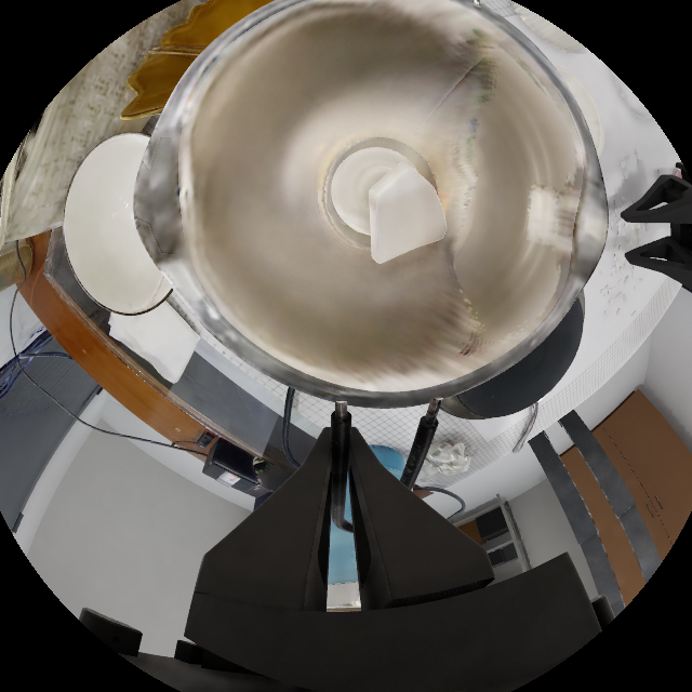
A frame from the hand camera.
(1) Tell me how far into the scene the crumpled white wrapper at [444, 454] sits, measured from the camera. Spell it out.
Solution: Twenty-six centimetres
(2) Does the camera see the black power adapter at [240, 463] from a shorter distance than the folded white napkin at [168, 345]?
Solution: No
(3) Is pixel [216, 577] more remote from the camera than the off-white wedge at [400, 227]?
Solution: No
